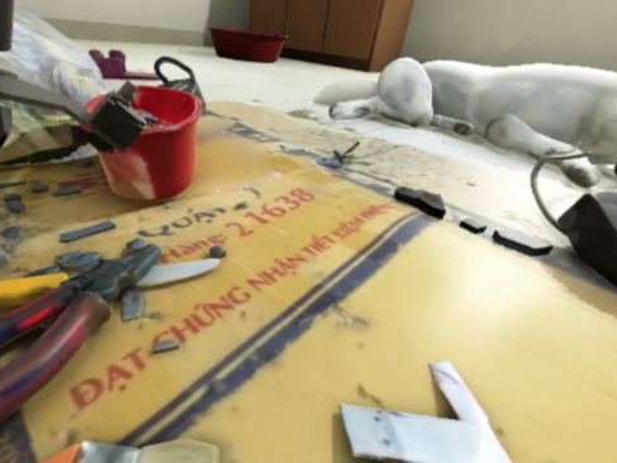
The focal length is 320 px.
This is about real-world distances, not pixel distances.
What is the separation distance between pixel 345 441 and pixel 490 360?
121mm

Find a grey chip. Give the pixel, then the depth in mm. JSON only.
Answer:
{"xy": [111, 225], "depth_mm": 283}

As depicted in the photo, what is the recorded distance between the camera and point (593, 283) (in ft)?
1.109

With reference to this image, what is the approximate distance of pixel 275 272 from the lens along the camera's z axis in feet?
0.877

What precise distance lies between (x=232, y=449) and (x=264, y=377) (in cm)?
4.2

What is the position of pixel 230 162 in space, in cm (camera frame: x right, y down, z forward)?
(-11.7, -10.2, 45.9)

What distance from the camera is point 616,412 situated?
21.5 cm

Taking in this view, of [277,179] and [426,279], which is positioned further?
[277,179]

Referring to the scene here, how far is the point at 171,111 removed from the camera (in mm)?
445

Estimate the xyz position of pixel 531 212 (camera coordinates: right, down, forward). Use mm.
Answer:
(301, -26, 474)

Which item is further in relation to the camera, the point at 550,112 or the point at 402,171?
the point at 550,112

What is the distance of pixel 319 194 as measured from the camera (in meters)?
0.407

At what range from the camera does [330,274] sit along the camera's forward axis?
279 mm

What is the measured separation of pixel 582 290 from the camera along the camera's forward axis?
0.324m

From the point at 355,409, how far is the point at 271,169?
346 mm

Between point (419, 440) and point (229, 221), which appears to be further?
point (229, 221)

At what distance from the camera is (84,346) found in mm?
181

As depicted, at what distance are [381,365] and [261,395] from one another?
0.258 ft
